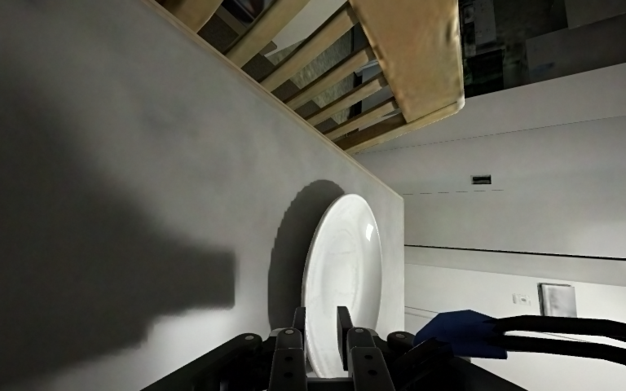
camera range to the spot at pixel [416, 118]: 17.2 inches
camera range to the chair seen at [411, 49]: 12.0 inches
camera range to the spot at pixel [137, 324]: 4.5 inches
camera range to the spot at pixel [99, 52]: 4.2 inches
camera range to the spot at pixel [456, 252]: 61.3 inches
camera range to the spot at pixel [277, 278]: 7.8 inches
more remote of the spot at pixel [174, 56] and the spot at pixel [579, 235]: the spot at pixel [579, 235]
